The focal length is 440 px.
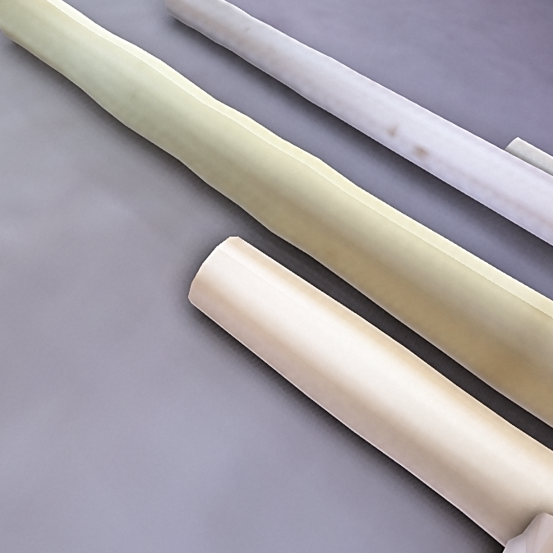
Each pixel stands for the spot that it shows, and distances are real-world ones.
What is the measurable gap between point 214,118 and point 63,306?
42 mm

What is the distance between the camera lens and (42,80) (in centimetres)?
9.7

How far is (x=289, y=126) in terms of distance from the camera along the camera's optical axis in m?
0.104

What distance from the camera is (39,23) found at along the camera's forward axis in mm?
89

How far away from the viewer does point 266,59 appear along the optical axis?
0.106 m

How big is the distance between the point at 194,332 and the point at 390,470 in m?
0.033

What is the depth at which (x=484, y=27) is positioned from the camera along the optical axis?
0.160 meters

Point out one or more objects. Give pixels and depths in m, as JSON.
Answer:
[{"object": "stick", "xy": [470, 439], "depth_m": 0.056}]

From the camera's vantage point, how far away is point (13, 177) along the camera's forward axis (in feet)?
0.257

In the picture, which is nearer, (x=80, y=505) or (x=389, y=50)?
(x=80, y=505)

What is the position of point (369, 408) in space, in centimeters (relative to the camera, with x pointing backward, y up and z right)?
(-5.8, -1.6, 1.1)

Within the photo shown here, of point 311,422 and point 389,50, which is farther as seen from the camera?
point 389,50

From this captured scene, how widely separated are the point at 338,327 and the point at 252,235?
2.9cm

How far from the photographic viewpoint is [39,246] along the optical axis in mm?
71

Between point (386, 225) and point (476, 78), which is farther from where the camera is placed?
point (476, 78)

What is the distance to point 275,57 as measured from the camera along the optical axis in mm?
104

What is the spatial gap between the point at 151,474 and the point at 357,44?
13.3 cm

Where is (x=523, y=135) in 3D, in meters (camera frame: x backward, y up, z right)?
(-0.119, 0.038, 0.066)
